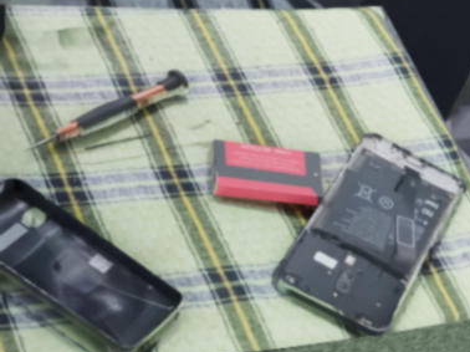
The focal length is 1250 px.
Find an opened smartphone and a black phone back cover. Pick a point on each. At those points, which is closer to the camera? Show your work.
Opened smartphone: at (369, 238), depth ≈ 79.0 cm
Black phone back cover: at (44, 253), depth ≈ 70.2 cm
Compare the depths: 70.2 < 79.0
Answer: black phone back cover
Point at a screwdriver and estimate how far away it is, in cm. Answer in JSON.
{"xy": [110, 111], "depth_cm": 78.2}
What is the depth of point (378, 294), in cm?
76.3
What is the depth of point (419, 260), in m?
0.795
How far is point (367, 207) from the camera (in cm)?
80.9
